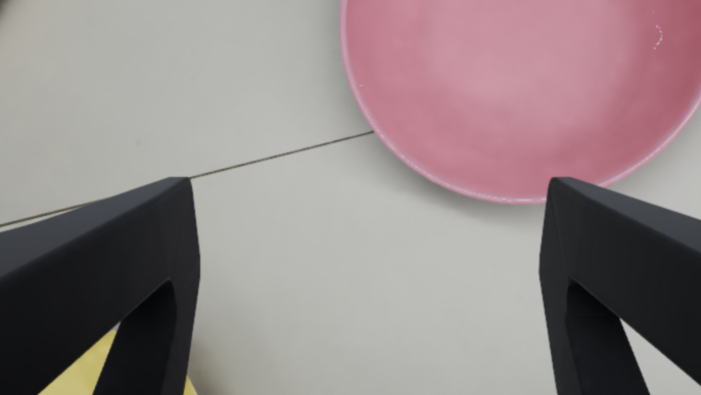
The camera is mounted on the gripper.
Input: Report the depth value at point (253, 228).
Output: 14.5 inches.
Input: What's the camera depth reading for point (689, 364)?
Output: 2.5 inches.
Input: Calculate the distance from point (320, 176) to point (501, 207).
Output: 3.0 inches.
Input: For point (501, 207) and point (39, 363), how much farther from the camera is the first?
Output: 11.2 inches.
Input: how far away is point (671, 148) from the camera in this shot
Output: 13.1 inches.
Input: Find the real distance, not the image one, between point (39, 363) and point (253, 228).
Output: 12.1 inches.
Input: Please estimate how far point (501, 364) lies from point (671, 148).
Output: 4.2 inches.
